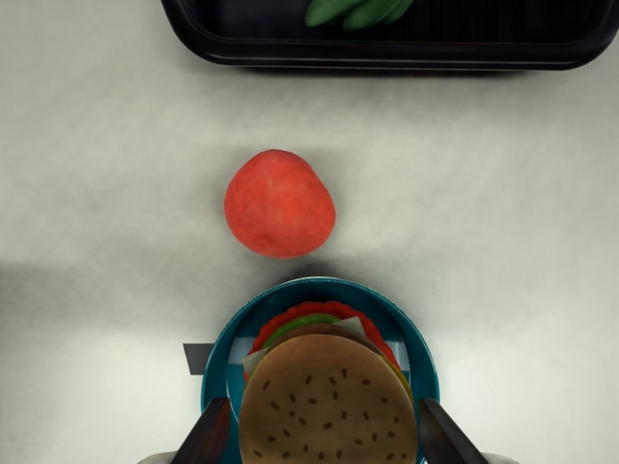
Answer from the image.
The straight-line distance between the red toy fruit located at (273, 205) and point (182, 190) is 8cm.
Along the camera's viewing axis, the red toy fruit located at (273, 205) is 10cm out.
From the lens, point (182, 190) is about 15cm away.
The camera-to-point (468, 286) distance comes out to 15cm.
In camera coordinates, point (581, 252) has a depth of 15cm.
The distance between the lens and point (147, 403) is 15cm.
